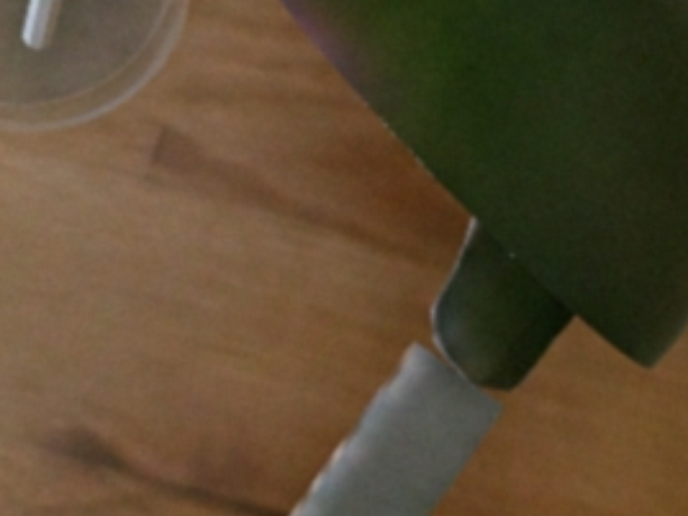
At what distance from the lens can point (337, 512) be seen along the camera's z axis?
110 millimetres

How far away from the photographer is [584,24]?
104 mm

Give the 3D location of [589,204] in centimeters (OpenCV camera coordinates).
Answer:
(2.5, -0.6, 10.3)

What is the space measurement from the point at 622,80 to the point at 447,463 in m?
0.04

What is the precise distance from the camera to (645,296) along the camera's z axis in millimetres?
112

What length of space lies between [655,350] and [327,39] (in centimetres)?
5.4

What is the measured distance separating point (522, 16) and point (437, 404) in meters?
0.04

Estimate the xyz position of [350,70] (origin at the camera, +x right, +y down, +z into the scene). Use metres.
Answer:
(0.001, -0.020, 0.104)

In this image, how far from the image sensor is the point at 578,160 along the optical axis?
0.335 ft

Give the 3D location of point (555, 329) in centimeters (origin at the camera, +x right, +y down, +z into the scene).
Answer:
(2.3, 0.8, 11.1)

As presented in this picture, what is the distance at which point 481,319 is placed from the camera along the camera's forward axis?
108 mm

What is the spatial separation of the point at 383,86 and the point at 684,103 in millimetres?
34

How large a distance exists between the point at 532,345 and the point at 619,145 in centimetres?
2.3

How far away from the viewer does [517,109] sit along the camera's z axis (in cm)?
10.1

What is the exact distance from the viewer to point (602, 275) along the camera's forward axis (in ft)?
0.35

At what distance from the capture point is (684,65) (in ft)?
0.36

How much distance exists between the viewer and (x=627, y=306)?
111mm
